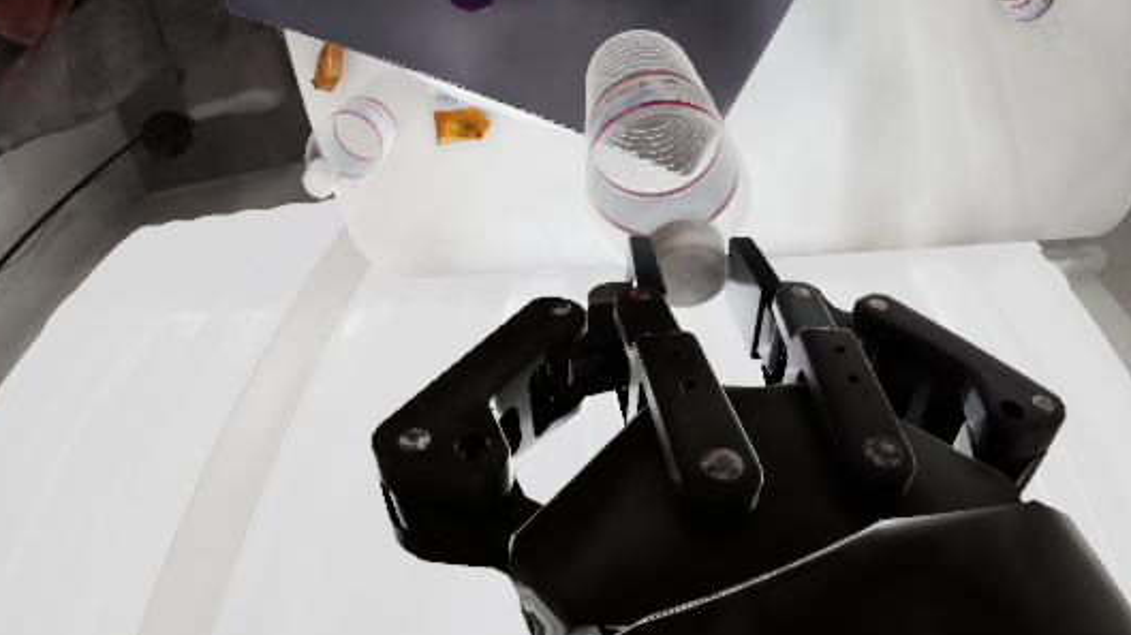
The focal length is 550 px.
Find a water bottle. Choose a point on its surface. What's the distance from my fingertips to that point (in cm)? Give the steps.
Where the fingertips would meet: at (686, 264), depth ~ 16.9 cm
Water bottle: at (640, 184), depth ~ 17.7 cm
Forward = object depth - fingertip depth = 17.7 - 16.9 = 0.8 cm
Right of the fingertips ~ -1.4 cm
Down from the fingertips ~ -2.6 cm
Distance = sqrt(forward**2 + right**2 + down**2) = sqrt(0.8**2 + (-1.4)**2 + (-2.6)**2) = 3.1 cm
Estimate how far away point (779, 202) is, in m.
0.606
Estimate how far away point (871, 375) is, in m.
0.086
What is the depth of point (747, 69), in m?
0.320
